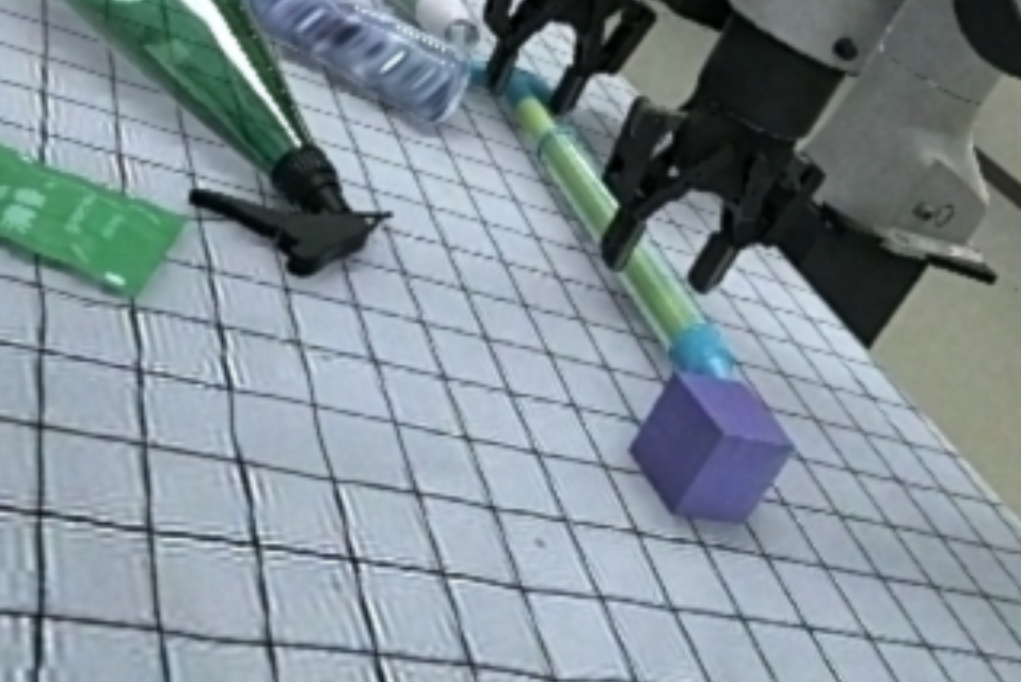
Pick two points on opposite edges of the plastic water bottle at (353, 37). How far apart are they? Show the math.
Physical size ~ 5.0 cm
Opposite edges: (336, 69), (370, 6)
Size in the image = sqrt((370 - 336)**2 + (69 - 6)**2) = 72 px
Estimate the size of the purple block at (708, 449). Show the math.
Physical size ~ 7.0 cm
Opposite edges: (650, 411), (768, 489)
Size in the image = sqrt((768 - 650)**2 + (489 - 411)**2) = 141 px
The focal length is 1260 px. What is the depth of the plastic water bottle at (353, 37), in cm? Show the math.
Depth = focal length * physical size / size in the image = 1260 * 5.0 / 72 = 87.5 cm
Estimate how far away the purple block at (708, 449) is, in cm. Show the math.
Depth = focal length * physical size / size in the image = 1260 * 7.0 / 141 = 62.6 cm
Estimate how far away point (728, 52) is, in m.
0.715
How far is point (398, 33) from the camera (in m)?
0.874
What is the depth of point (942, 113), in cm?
113.2
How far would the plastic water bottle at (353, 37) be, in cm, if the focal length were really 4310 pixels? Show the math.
Depth = focal length * physical size / size in the image = 4310 * 5.0 / 72 = 299.3 cm
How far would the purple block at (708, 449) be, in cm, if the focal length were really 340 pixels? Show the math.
Depth = focal length * physical size / size in the image = 340 * 7.0 / 141 = 16.9 cm
